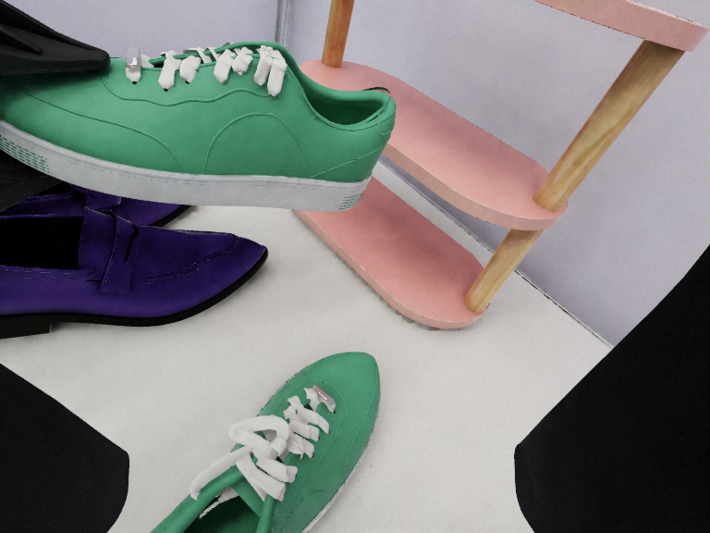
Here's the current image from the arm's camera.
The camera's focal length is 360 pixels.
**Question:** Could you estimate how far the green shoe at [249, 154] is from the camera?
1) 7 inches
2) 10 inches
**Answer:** 2

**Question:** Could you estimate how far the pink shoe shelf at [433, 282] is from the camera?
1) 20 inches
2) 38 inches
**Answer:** 1

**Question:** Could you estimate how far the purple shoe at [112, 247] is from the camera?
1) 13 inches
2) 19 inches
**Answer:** 1

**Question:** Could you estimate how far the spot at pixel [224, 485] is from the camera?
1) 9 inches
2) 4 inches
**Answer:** 1

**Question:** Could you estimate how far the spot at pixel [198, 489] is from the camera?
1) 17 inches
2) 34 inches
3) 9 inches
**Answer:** 3

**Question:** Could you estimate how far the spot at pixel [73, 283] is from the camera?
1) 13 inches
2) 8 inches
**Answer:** 1

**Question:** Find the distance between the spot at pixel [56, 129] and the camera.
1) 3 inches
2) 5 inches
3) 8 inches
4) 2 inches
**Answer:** 3

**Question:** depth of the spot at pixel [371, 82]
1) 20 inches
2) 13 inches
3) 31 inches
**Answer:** 1

